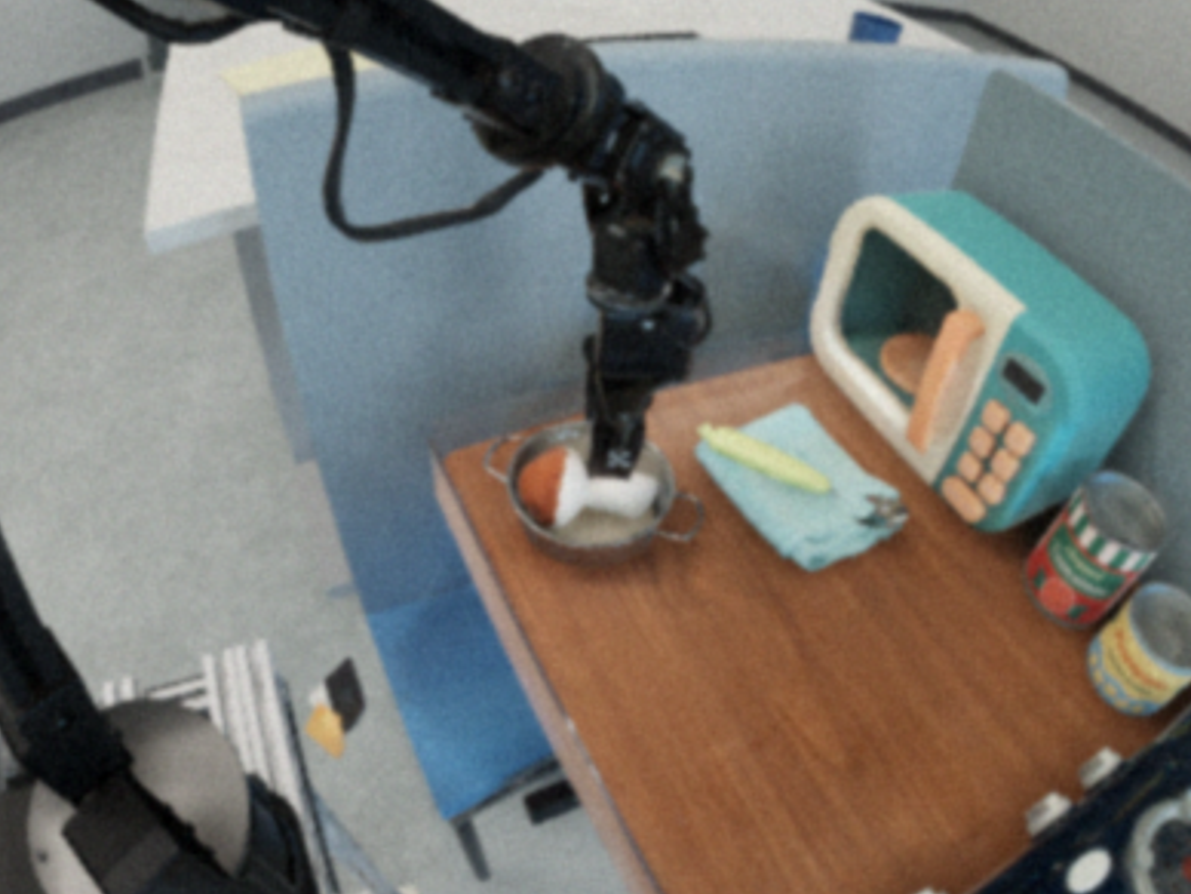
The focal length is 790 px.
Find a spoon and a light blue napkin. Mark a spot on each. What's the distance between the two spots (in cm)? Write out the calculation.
Spoon: at (750, 450), depth ≈ 50.8 cm
Light blue napkin: at (802, 523), depth ≈ 48.5 cm
Difference in the image plane ≈ 5.6 cm
Depth difference = 50.8 − 48.5 = 2.3 cm
Distance = √(difference in the image plane² + depth difference²) = √(5.6² + 2.3²) = 6.1 cm
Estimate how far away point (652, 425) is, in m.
0.544
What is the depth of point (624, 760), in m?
0.381
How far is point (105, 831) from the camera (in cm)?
18.0
